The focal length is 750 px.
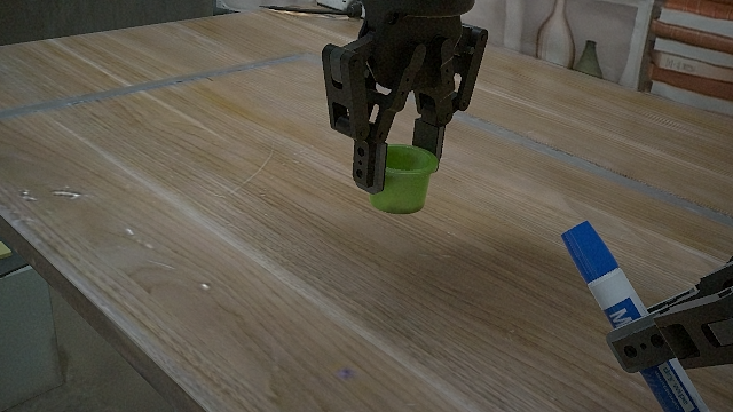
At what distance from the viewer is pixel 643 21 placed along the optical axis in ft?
3.02

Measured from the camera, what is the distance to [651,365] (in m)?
0.35

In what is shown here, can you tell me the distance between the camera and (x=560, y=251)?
1.912ft

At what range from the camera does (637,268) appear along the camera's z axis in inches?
22.40

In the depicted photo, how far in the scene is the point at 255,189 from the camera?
0.64 m

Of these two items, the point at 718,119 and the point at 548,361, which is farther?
the point at 718,119

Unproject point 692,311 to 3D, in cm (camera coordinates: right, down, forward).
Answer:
(12.5, 4.1, 28.7)

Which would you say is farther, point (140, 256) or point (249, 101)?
point (249, 101)

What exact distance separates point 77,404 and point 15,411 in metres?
0.12

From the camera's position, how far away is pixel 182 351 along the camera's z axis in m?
0.44

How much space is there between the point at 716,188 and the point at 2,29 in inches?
77.80

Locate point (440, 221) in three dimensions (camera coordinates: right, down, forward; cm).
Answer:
(6.0, 1.3, 61.0)

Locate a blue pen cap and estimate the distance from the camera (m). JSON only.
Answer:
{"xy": [588, 252], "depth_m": 0.371}

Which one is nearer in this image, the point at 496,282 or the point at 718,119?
the point at 496,282

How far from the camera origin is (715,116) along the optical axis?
0.89m

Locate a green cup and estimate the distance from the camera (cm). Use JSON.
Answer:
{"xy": [404, 159], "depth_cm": 54.7}

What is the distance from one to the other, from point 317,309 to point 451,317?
0.291ft

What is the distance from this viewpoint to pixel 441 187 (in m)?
0.67

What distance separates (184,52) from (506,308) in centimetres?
61.1
